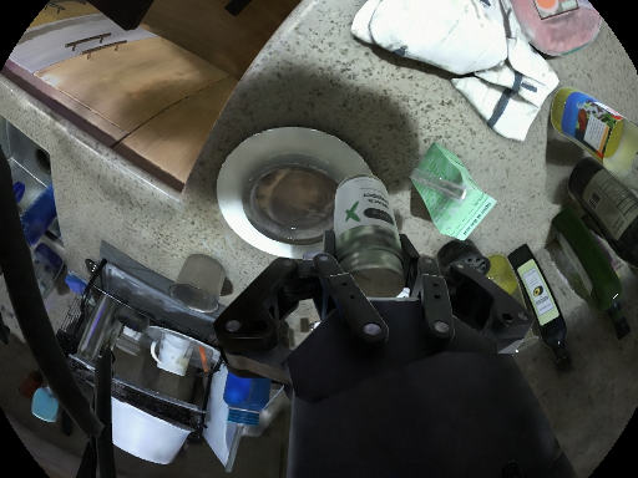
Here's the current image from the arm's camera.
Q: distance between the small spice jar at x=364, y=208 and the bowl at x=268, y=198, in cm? Best guess: 21.1 cm.
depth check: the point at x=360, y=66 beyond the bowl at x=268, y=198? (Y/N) N
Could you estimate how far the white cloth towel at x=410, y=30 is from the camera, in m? About 0.157 m.
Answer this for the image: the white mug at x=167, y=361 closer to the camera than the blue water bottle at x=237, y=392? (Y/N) N
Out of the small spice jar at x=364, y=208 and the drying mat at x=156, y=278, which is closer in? It's the small spice jar.
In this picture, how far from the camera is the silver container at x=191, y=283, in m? Somewhere near 0.391 m.
